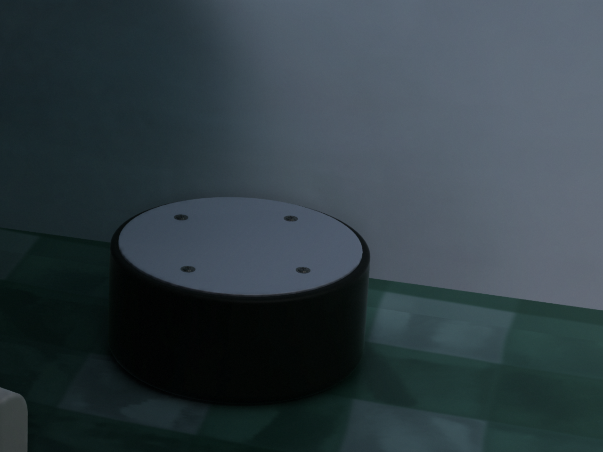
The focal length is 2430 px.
Depth to the spot at (272, 338), please.

0.559 m

Compute the depth of the spot at (338, 253) in camera coordinates.

0.580 m

depth from camera for the spot at (129, 222)

0.591 m

What's the depth of the spot at (272, 212) in this frame?

0.601 m

From this vantage point, how far off is the spot at (266, 351)?

0.560 m

Next, the distance between the spot at (123, 274) and the spot at (261, 325).

0.036 m

How far back from the lens is the spot at (123, 274)?

0.568 m

